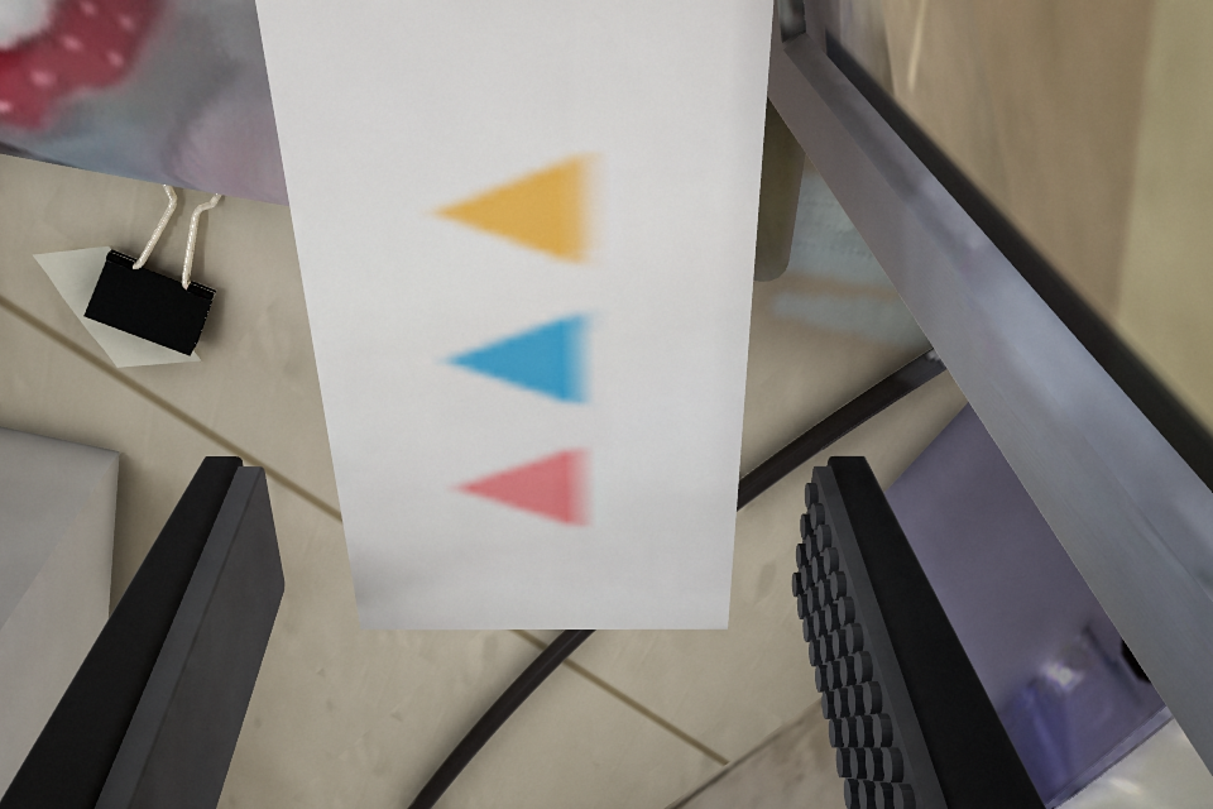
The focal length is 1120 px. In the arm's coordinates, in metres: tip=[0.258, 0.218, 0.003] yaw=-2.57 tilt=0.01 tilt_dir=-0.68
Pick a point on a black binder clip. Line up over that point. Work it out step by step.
Black binder clip: at (152, 320)
Where the gripper would land: (547, 244)
Gap right in the picture ≈ -0.093 m
Gap up in the picture ≈ -0.033 m
Picture right, in the arm's axes = (cos(yaw), sin(yaw)) = (cos(-2.57), sin(-2.57)) = (-0.841, -0.541)
Picture up, in the arm's axes = (-sin(yaw), cos(yaw)) = (0.541, -0.841)
Move = gap right · picture right + gap up · picture up = -0.093 · (-0.841, -0.541) + (-0.033) · (0.541, -0.841) = (0.060, 0.078) m
Target = tip + move = (0.258, 0.218) + (0.060, 0.078) = (0.318, 0.296) m
Distance to move = √(0.060² + 0.078²) = 0.098 m
Lined up to begin with (within 0.02 m)? 0.098 ≥ 0.02, so no
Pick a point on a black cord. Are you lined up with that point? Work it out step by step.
Black cord: at (789, 454)
Where the gripper would land: (547, 244)
Gap right in the picture ≈ 0.061 m
Gap up in the picture ≈ -0.074 m
Picture right, in the arm's axes = (cos(yaw), sin(yaw)) = (cos(-2.57), sin(-2.57)) = (-0.841, -0.541)
Picture up, in the arm's axes = (-sin(yaw), cos(yaw)) = (0.541, -0.841)
Move = gap right · picture right + gap up · picture up = 0.061 · (-0.841, -0.541) + (-0.074) · (0.541, -0.841) = (-0.091, 0.029) m
Target = tip + move = (0.258, 0.218) + (-0.091, 0.029) = (0.167, 0.247) m
Distance to move = √((-0.091)² + 0.029²) = 0.096 m
Lined up (within 0.02 m)? 0.096 ≥ 0.02, so no
